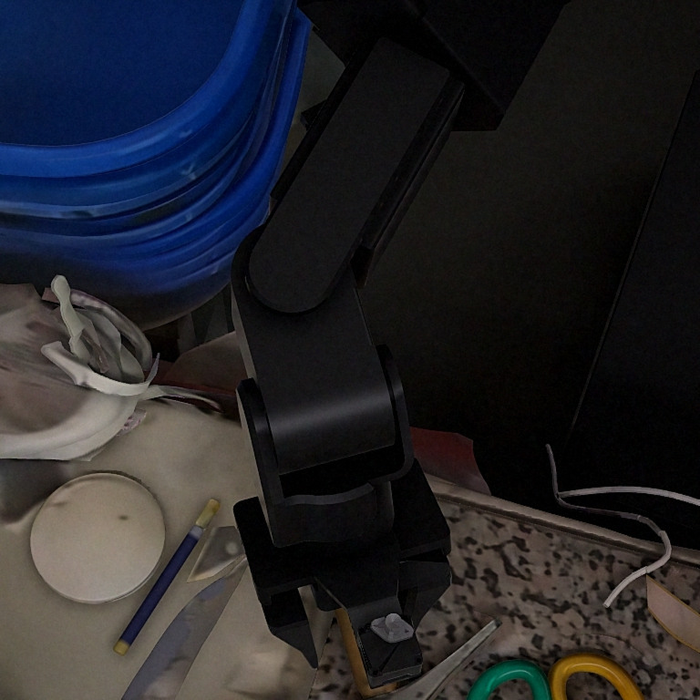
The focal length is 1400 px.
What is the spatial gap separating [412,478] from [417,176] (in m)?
0.162

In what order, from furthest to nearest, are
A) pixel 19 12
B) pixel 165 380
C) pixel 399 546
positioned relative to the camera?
pixel 19 12 → pixel 165 380 → pixel 399 546

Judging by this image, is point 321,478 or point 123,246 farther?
point 123,246

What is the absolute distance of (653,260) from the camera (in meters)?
1.501

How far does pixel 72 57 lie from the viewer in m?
1.123

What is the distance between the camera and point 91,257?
38.00 inches

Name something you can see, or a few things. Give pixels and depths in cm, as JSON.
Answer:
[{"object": "pale grey strip", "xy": [162, 674], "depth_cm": 80.4}, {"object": "white cord", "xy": [656, 564], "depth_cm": 81.1}, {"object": "navy pen", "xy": [132, 625], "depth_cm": 80.9}, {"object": "scissors", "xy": [536, 681], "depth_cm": 78.0}]

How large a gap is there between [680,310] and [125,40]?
0.662 meters

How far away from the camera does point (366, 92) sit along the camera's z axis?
2.217ft

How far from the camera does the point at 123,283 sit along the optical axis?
1007mm

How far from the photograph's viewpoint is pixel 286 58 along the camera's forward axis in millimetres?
1027

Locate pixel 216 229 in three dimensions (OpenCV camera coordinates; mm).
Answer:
(-95, -86, 1000)

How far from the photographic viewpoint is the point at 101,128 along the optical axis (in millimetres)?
1092

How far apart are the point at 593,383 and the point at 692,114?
14.37 inches

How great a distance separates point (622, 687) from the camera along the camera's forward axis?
2.563 ft

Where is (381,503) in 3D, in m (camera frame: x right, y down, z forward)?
(0.016, 0.076, 0.695)

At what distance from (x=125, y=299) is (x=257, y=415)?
40.9 cm

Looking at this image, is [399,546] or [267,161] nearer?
[399,546]
